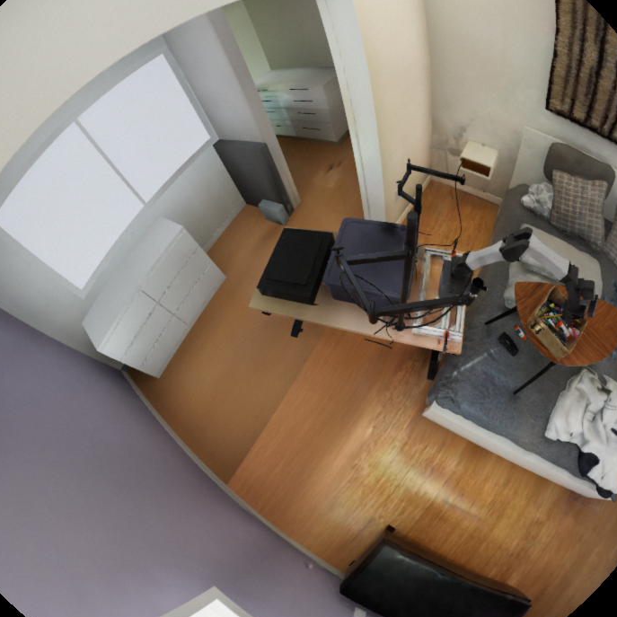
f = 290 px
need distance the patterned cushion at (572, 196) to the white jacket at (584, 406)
1.41 m
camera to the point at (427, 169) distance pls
1.25 m
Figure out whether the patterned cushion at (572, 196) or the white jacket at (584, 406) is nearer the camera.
The white jacket
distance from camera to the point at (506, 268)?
1.60 m
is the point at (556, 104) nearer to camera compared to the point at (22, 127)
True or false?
False
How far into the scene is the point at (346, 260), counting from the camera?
0.84 m
